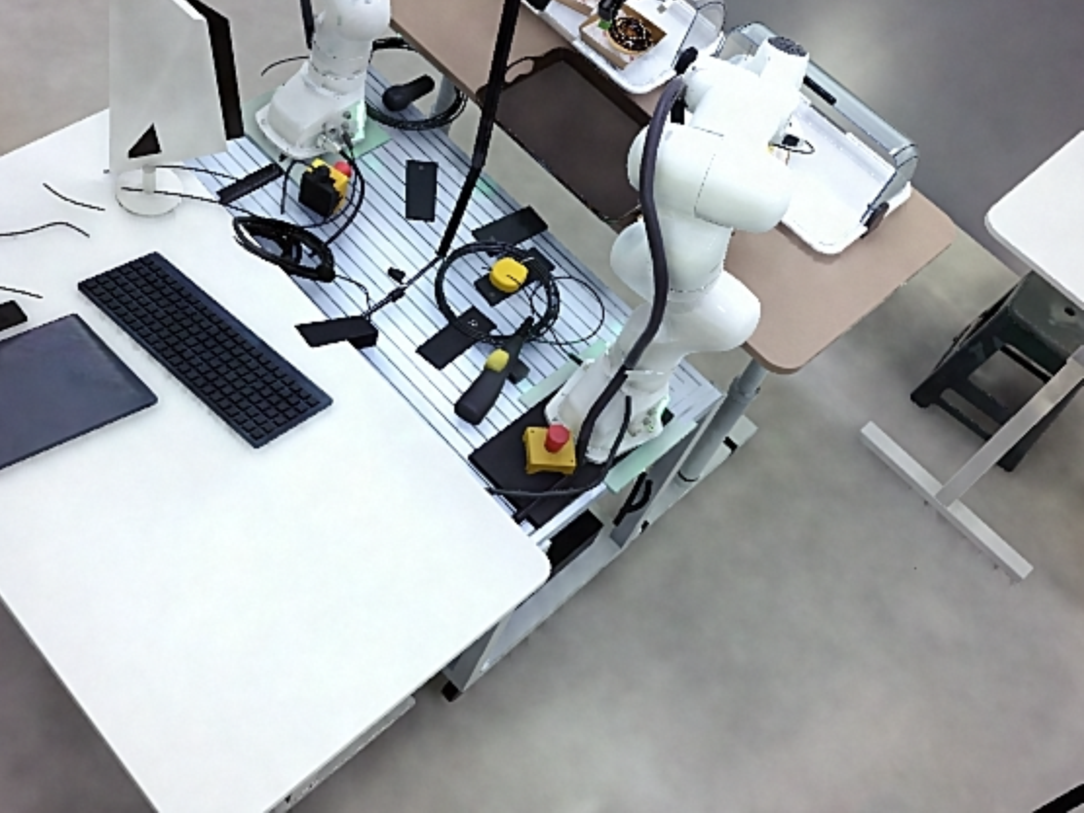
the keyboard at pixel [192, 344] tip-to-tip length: 0.43 meters
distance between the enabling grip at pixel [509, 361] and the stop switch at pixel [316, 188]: 0.48 meters
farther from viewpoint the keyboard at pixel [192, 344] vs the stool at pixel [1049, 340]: the stool
